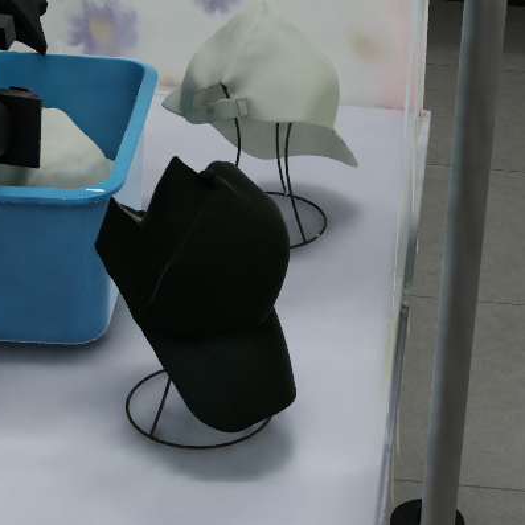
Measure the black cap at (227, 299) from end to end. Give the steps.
Actual span: about 22.5 cm
Endpoints: (157, 183), (291, 403)
Span in the image = sqrt((291 - 157)^2 + (403 - 183)^2) = 258 px
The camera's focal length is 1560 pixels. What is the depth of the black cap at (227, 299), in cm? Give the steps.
Distance from the camera = focal length * actual span / span in the image = 1560 * 22.5 / 258 = 136.0 cm
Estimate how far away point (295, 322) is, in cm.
160.2
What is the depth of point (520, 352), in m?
2.952
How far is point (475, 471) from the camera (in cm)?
262.7
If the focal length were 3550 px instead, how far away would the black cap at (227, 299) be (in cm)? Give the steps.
Distance from the camera = focal length * actual span / span in the image = 3550 * 22.5 / 258 = 309.6 cm
